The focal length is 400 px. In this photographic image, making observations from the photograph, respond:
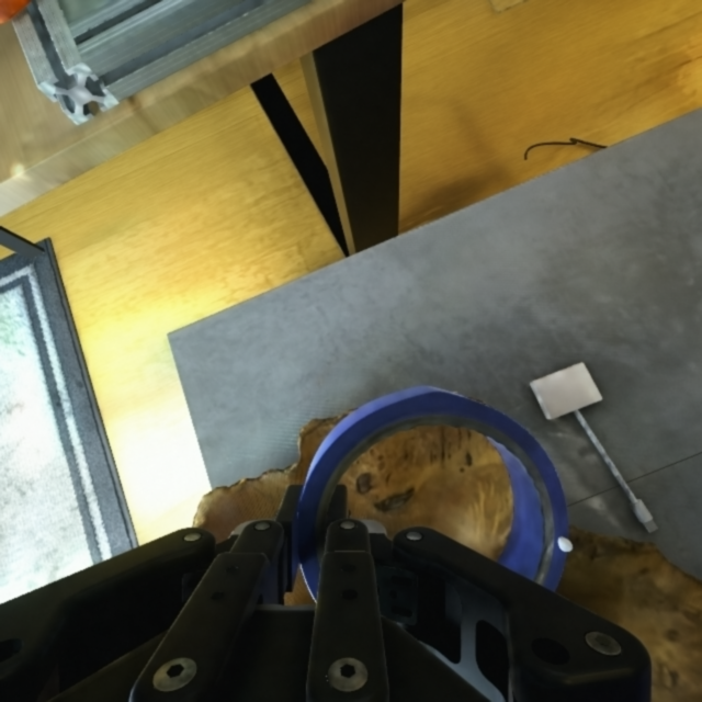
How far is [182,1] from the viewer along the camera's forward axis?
281 mm

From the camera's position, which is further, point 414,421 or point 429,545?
point 414,421

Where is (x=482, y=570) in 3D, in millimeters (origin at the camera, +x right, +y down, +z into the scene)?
(30, 51, 93)

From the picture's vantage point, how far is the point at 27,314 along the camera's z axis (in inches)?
47.28

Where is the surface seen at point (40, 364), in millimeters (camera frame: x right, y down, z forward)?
(-898, 40, 1161)

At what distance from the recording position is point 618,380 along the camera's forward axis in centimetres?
27.1

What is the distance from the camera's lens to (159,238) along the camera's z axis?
1.213m

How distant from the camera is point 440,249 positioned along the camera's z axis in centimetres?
30.5

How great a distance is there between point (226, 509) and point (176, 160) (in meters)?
1.331

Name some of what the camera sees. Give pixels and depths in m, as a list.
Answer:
- blue masking tape [532,484]: 0.140 m
- white rectangular block [559,395]: 0.267 m

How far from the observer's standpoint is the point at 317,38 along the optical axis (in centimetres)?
33.2

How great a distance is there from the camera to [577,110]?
1.145 metres

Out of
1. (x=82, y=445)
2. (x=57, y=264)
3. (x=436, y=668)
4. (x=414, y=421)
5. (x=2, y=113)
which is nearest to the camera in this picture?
(x=436, y=668)

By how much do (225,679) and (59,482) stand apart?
130.6 cm

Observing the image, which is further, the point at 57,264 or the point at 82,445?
the point at 57,264

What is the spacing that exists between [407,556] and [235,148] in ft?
4.549

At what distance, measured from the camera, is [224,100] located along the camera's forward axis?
129.5cm

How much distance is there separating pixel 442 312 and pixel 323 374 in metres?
0.099
